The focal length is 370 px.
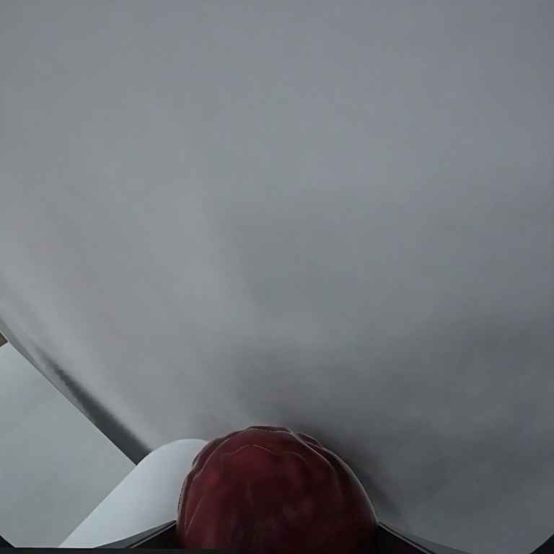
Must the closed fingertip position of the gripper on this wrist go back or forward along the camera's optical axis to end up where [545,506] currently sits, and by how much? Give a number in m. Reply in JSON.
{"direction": "back", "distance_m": 0.045}

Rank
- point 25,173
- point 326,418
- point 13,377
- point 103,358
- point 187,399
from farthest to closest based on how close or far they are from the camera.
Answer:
point 13,377
point 103,358
point 187,399
point 25,173
point 326,418

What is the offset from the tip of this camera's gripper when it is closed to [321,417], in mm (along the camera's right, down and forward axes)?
(17, -41, 1)

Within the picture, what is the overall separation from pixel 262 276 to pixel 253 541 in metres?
0.07

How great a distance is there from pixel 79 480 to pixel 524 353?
20.20 inches

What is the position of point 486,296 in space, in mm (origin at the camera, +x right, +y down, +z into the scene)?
(39, 4, 69)

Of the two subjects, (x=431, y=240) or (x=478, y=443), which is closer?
(x=431, y=240)

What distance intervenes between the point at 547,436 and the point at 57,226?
219 mm

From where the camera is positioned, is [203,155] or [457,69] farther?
[203,155]

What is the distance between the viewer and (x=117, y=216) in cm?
14.6

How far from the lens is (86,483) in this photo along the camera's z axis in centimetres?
43.5

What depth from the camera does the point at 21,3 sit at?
0.344 ft

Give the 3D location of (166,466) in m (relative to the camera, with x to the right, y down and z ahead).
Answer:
(-0.054, 0.092, 0.180)

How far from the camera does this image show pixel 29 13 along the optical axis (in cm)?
10.5

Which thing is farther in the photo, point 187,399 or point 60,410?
point 60,410

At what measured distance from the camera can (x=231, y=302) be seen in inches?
5.10

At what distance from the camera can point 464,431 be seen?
3.68 inches

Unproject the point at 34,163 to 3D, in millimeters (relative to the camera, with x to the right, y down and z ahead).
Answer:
(-108, -51, 167)

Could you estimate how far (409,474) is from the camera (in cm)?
12.2

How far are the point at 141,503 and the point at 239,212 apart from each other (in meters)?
0.15

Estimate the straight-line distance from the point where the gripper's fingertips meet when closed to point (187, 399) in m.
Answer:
0.12

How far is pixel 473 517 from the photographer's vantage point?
0.372 feet

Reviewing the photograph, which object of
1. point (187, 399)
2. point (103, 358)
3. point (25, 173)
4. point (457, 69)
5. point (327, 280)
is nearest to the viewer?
point (457, 69)

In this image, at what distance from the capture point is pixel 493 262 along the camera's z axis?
64 mm

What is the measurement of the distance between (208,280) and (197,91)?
0.211ft

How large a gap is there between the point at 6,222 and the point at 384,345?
0.922ft

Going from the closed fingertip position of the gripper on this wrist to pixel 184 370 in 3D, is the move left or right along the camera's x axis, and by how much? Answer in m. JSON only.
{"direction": "left", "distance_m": 0.050}
